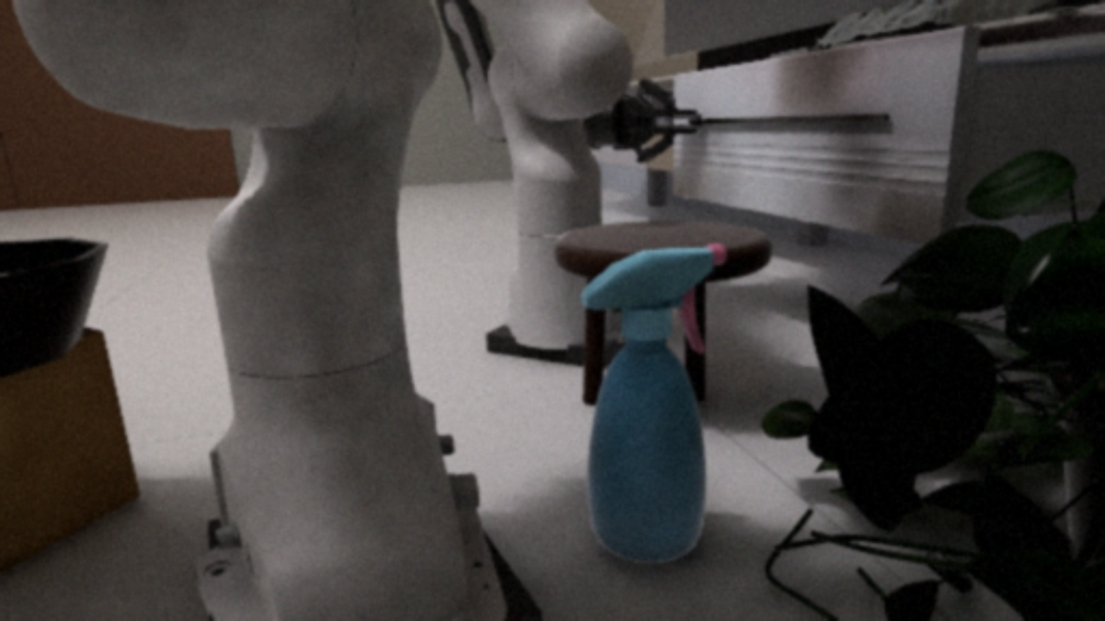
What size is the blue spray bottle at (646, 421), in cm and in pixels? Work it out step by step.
Physical size ≈ 15.2 cm
Edges: (646, 340), (646, 562)
Size in pixels = 562 - 340 = 222 px
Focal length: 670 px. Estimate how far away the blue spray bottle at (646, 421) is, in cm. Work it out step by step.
Distance = focal length · physical size / size in pixels = 670 · 15.2 / 222 = 45.9 cm
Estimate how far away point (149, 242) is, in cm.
196.7
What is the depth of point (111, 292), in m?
1.349
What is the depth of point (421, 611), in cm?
36.1
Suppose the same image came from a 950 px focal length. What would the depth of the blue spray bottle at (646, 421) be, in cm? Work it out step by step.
Distance = focal length · physical size / size in pixels = 950 · 15.2 / 222 = 65.0 cm
